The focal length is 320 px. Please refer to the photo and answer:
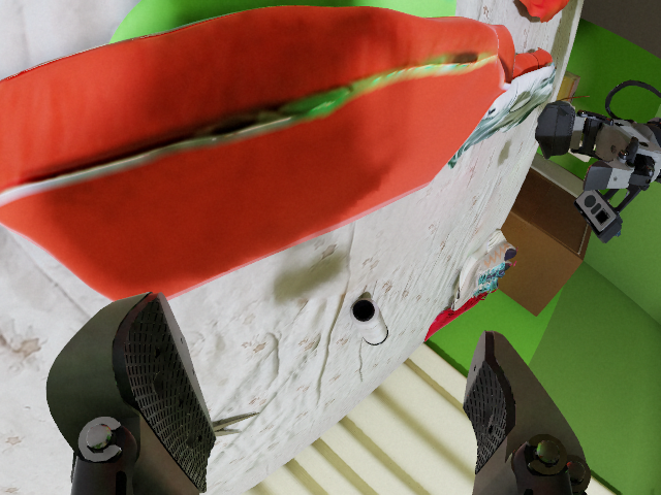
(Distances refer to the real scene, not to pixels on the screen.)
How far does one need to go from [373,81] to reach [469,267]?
0.840 m

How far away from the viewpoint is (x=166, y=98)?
8.7 centimetres

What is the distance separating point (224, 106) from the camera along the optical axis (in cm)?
9.1

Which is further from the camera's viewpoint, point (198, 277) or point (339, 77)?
point (198, 277)

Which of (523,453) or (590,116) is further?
(590,116)

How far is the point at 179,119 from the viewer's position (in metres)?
0.087

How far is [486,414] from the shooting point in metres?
0.068

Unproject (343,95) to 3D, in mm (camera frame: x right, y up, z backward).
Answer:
(5, 61, -120)

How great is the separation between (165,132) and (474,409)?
0.120 m

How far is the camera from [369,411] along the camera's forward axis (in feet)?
3.300

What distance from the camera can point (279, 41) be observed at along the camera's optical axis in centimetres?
9.7

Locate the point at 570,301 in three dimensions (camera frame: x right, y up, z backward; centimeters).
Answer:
(139.1, -31.4, -150.3)

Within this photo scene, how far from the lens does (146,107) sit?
0.086 meters

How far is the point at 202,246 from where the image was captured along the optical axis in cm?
12.9

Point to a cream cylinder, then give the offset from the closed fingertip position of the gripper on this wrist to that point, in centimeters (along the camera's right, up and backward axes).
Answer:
(369, 309), offset (5.2, -5.7, -33.4)

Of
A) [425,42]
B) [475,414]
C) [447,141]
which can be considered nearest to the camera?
[475,414]

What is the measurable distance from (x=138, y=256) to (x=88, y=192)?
3.9cm

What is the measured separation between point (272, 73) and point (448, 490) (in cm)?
119.3
